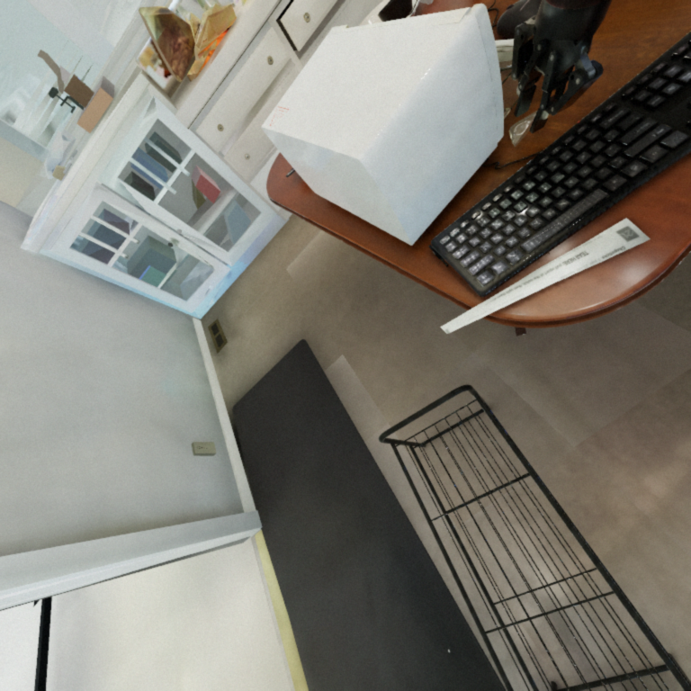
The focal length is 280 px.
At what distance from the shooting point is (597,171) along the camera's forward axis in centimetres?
38.1

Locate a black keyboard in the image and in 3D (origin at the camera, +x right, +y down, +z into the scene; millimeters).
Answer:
(623, 160), at (361, -240, 369)

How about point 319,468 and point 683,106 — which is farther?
point 319,468

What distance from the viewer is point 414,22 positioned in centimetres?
39.3

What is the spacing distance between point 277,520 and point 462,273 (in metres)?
1.460

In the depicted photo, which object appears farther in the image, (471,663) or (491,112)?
(471,663)

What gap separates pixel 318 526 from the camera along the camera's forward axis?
1277 millimetres

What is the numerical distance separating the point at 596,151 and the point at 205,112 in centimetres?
195.4

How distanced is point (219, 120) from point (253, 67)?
0.320 metres

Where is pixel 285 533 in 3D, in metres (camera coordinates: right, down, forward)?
(-0.285, 0.893, 1.354)

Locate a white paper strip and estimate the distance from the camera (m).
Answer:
(623,236), 0.352 m

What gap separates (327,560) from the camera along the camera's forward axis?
1.208 metres

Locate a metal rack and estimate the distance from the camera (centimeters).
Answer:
(608,578), 56.4 centimeters

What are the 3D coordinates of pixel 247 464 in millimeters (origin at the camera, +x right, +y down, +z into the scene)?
(-557, 680, 1622)

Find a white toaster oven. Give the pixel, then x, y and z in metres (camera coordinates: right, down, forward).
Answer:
[391, 115], at (0.058, -0.287, 0.355)

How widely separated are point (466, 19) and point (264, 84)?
1787 millimetres

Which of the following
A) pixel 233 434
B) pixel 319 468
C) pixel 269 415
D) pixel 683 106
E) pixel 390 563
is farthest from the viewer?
pixel 233 434

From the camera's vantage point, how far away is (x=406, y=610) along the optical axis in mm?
1003

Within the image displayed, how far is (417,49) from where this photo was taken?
0.371 m

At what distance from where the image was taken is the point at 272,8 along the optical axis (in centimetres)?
144.8

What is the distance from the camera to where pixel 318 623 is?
1143mm
